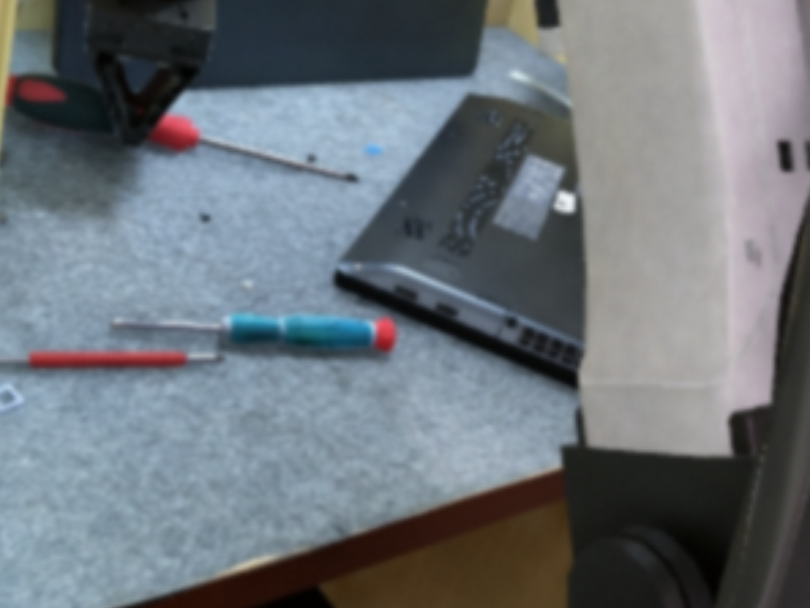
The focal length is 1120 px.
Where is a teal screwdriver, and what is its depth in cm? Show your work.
Location: (383, 336)
Edge pixels: (109, 325), (395, 335)
Apparent size = sqrt((395 - 109)^2 + (335 - 325)^2) = 286 px
True size: about 13.4 cm
Depth = focal length * true size / apparent size = 1120 * 13.4 / 286 = 52.5 cm
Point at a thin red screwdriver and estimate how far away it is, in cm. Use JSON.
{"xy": [173, 355], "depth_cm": 48.6}
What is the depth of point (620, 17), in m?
0.283
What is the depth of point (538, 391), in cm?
54.0
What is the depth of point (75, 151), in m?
0.632
